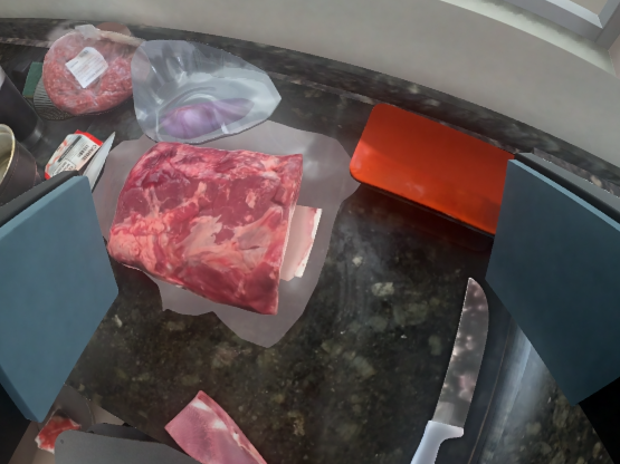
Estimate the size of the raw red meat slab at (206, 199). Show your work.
Physical size ≈ 19.6 cm
Edge pixels: (189, 292), (216, 148)
Size in the image = √((216 - 189)² + (292 - 148)²) = 147 px
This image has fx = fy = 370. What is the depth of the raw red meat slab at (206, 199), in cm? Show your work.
Distance = focal length · physical size / size in the image = 370 · 19.6 / 147 = 49.3 cm
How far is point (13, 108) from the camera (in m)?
0.548
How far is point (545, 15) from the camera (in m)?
0.389
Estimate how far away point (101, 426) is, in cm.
86.3
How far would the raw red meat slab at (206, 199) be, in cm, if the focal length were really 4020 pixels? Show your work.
Distance = focal length · physical size / size in the image = 4020 · 19.6 / 147 = 536.0 cm
